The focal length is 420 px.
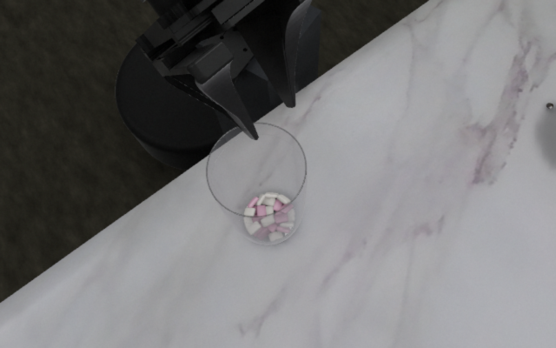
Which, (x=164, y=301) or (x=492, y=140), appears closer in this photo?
(x=164, y=301)

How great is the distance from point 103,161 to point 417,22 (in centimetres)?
106.9

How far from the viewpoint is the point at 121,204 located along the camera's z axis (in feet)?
4.20

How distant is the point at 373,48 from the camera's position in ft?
1.92

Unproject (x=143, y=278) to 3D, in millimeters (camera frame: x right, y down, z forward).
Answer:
(-153, 119, 479)

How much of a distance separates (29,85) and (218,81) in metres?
1.51

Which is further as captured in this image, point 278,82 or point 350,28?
point 350,28

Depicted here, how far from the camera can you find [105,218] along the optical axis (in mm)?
1266

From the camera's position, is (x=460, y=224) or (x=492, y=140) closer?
(x=460, y=224)

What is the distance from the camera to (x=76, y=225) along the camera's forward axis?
4.142 feet

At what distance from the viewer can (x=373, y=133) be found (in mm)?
529

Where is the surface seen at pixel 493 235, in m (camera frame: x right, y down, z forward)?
(0.244, 0.069, 0.476)

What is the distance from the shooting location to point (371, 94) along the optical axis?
0.55 metres

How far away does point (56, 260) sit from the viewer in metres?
1.23

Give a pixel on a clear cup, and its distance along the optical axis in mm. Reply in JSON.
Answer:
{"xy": [240, 163], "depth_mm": 430}

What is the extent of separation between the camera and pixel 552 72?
1.796 ft

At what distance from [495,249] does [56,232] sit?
47.35 inches

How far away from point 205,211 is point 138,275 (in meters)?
0.10
